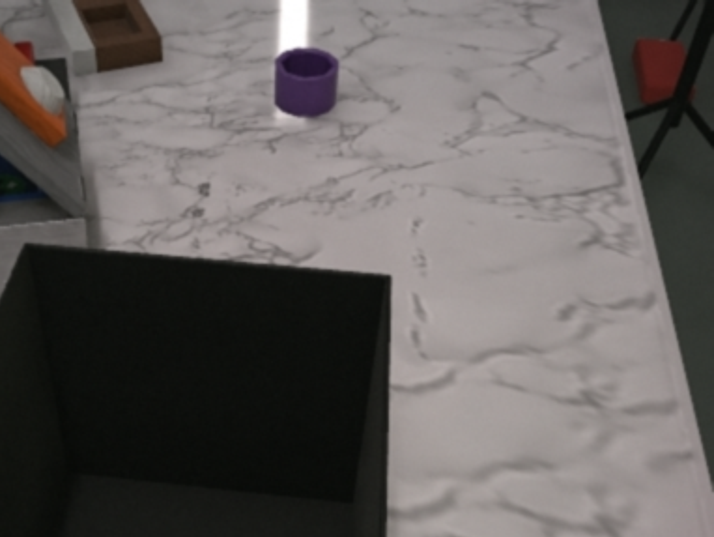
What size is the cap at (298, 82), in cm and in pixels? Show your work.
Actual size ≈ 4.4 cm
Endpoints: (275, 82), (338, 82)
Size in pixels = 338 − 275 = 63 px
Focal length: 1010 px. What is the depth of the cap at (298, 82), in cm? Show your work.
Distance = focal length × actual size / size in pixels = 1010 × 4.4 / 63 = 70.5 cm
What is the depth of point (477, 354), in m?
0.545
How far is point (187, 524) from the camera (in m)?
0.462
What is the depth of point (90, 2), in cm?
78.8
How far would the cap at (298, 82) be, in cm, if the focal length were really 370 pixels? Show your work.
Distance = focal length × actual size / size in pixels = 370 × 4.4 / 63 = 25.8 cm
